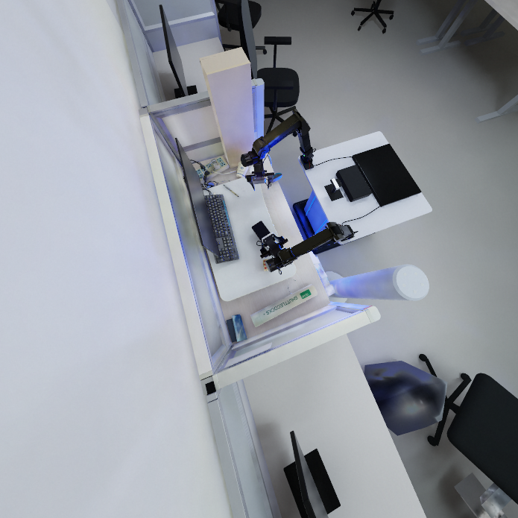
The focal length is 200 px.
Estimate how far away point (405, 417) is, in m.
1.228
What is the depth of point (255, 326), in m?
1.059
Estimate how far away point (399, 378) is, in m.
1.420
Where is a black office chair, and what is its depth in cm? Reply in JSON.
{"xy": [502, 444], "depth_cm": 114.1}
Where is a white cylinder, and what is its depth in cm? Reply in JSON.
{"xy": [396, 279], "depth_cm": 83.5}
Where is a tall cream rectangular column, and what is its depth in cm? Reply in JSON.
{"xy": [229, 92], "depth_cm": 90.8}
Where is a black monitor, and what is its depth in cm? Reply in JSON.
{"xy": [207, 233], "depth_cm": 92.9}
